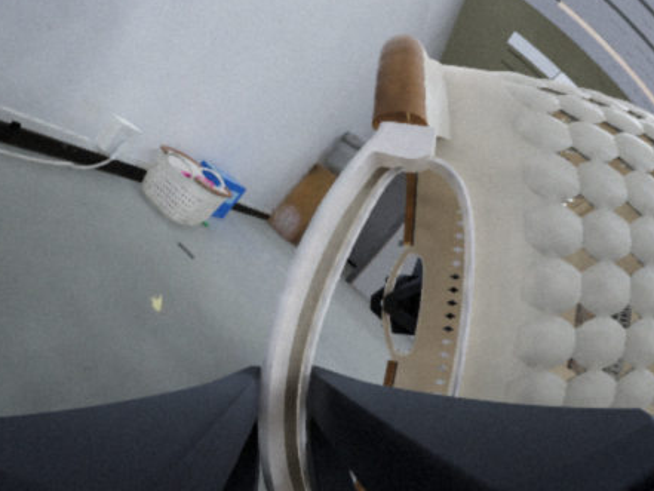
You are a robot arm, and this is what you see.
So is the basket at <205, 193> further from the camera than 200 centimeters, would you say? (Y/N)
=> N.
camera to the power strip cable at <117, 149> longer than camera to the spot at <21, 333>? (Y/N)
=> Y.
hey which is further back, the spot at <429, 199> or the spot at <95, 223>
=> spot at <95, 223>
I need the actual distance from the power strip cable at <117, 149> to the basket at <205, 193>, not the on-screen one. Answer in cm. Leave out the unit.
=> 28
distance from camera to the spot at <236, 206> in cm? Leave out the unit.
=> 195
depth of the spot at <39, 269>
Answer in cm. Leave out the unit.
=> 35
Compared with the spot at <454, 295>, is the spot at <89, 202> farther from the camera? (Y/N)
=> Y.
